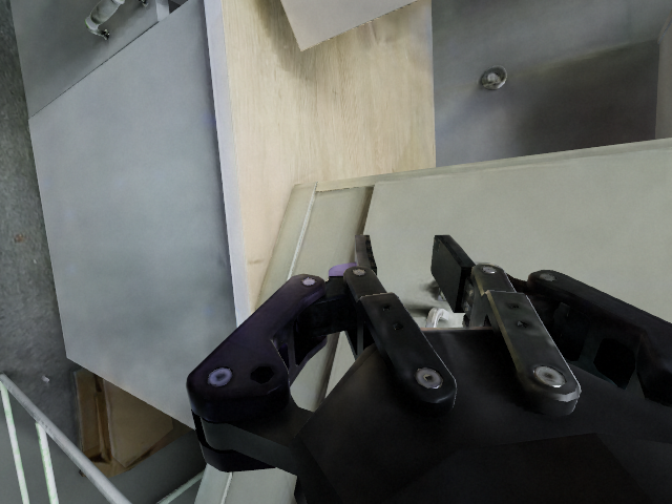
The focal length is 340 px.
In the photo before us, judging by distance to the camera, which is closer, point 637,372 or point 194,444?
point 637,372

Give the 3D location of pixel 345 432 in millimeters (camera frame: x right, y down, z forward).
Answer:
(2, 36, 68)

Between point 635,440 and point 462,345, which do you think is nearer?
point 635,440

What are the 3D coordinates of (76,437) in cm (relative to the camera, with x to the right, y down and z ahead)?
(-76.4, 54.5, 99.1)

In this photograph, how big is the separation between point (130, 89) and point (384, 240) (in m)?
0.477

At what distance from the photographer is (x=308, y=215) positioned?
40.6 centimetres

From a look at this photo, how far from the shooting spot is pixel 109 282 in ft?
2.165

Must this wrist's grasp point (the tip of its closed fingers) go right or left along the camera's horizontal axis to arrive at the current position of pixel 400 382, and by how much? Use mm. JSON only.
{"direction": "left", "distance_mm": 18}

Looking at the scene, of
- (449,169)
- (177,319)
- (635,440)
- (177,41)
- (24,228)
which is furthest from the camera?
(24,228)

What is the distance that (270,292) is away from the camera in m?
0.388

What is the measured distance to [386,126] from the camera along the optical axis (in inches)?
25.69

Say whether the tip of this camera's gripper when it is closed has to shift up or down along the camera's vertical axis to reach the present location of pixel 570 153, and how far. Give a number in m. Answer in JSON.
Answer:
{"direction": "up", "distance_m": 0.079}

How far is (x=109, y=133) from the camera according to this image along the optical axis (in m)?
0.577

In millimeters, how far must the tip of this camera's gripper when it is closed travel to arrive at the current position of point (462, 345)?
84

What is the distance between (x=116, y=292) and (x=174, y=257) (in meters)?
0.238

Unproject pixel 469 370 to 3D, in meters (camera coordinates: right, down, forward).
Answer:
(0.033, 0.029, 0.083)

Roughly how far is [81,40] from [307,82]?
455 mm

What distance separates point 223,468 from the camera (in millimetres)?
84

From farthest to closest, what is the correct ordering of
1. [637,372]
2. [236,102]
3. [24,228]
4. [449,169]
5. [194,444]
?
[194,444] > [24,228] > [236,102] > [449,169] > [637,372]

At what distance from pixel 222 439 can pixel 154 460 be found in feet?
4.694

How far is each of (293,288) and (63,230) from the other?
0.896 metres

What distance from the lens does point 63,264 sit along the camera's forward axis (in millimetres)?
800

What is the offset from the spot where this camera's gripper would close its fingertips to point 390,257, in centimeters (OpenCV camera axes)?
(1.7, 0.5, 13.9)

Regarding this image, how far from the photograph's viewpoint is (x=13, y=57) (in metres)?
0.867

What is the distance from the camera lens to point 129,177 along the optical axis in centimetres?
55.7

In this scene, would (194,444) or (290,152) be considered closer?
(290,152)

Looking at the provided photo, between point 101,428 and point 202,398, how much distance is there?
4.125 feet
